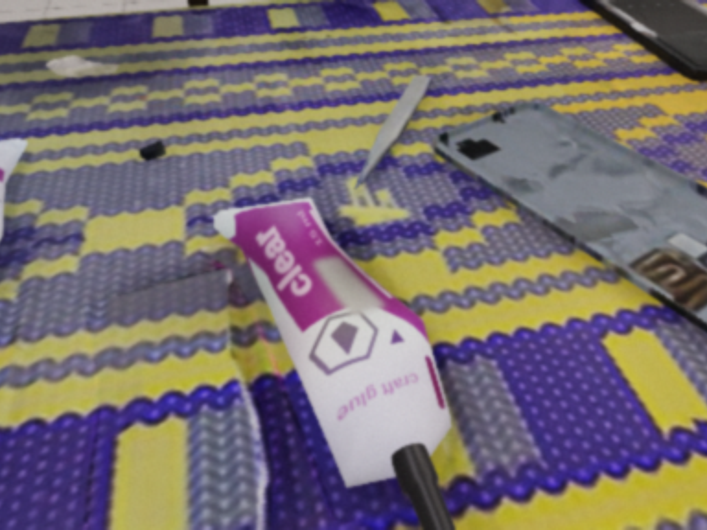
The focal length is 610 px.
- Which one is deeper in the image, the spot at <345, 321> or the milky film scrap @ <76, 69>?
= milky film scrap @ <76, 69>
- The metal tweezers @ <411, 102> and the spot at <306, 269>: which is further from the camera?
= metal tweezers @ <411, 102>
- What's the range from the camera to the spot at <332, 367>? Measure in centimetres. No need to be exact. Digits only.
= 18
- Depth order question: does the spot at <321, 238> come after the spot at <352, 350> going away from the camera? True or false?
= true
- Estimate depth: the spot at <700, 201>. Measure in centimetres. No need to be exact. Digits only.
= 26
